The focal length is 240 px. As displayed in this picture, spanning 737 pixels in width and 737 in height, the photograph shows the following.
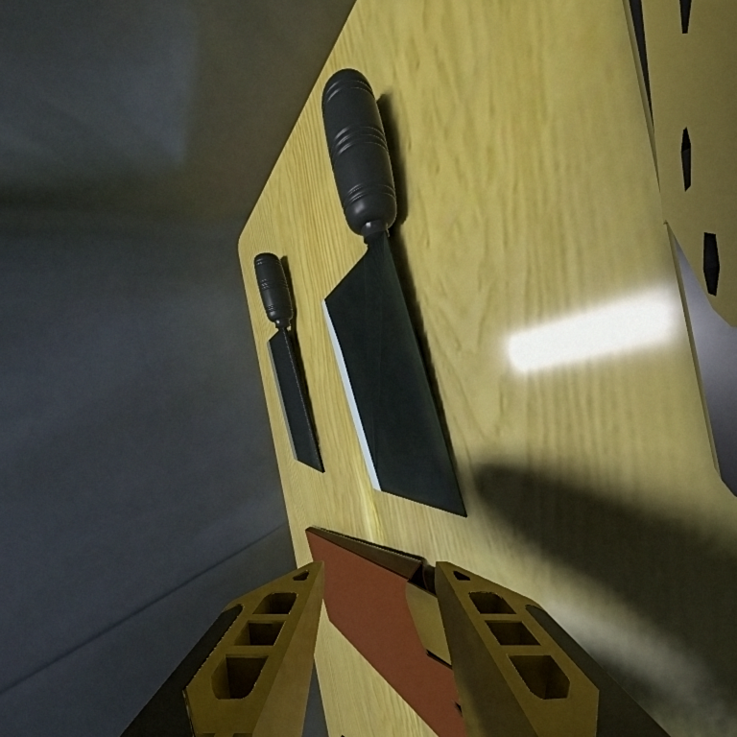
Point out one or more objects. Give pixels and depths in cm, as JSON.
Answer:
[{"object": "black cleaver", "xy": [281, 310], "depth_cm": 28.4}]

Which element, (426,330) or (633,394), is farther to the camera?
(426,330)

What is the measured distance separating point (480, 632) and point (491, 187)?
0.597ft

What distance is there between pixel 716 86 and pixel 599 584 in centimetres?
18.1

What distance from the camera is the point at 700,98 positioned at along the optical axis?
0.020 meters

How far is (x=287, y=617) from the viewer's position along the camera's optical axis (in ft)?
0.240

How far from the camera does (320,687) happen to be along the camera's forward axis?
0.415m

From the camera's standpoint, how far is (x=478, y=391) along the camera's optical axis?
14.6 centimetres

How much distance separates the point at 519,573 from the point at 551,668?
10.3 centimetres

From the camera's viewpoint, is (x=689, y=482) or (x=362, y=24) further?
(x=362, y=24)

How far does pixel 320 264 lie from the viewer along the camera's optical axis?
0.816 ft

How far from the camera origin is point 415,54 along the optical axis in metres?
0.147

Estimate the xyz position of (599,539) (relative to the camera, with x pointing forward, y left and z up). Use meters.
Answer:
(0.114, -0.109, -0.081)

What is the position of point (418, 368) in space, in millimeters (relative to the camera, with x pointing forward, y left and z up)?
(163, -34, 0)

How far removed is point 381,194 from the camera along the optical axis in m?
0.149

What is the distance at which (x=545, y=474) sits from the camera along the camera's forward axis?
126 millimetres

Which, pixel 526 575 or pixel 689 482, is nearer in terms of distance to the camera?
pixel 689 482
